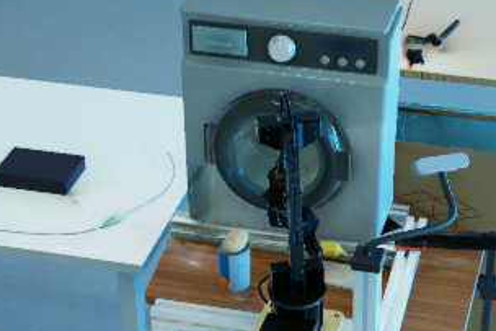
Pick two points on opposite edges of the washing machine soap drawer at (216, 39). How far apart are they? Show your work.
Physical size ≈ 10.1 cm
Edges: (192, 37), (246, 43)
Size in pixels = √((246 − 192)² + (43 − 37)²) = 54 px
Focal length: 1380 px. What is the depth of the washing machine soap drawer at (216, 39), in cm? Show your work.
Depth = focal length × physical size / size in pixels = 1380 × 10.1 / 54 = 258.1 cm
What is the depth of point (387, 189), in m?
2.682
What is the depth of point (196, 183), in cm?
267.6
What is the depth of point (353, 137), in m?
2.542
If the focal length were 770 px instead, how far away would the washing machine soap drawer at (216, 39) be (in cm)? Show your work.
Depth = focal length × physical size / size in pixels = 770 × 10.1 / 54 = 144.0 cm
